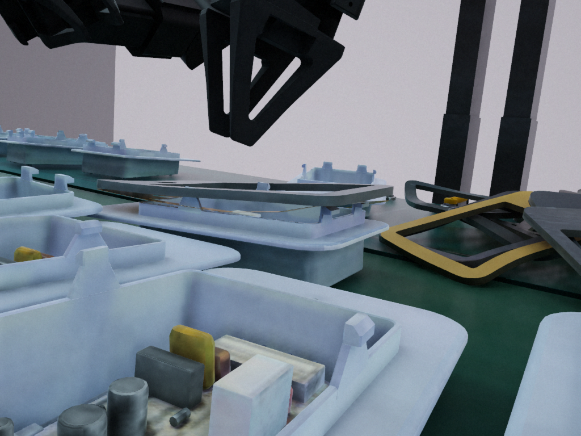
**Need depth of the plastic housing at (x=59, y=154) from the camera. [centimetres]**
Approx. 70.4 cm.

**Give me the depth of point (x=37, y=206). [centimetres]**
Approx. 25.9 cm.

**Range to the grey gasket at (x=346, y=190) in centimetres?**
Approx. 26.5 cm.

**which is nearer, point (x=125, y=339) or point (x=323, y=3)**
Point (x=125, y=339).

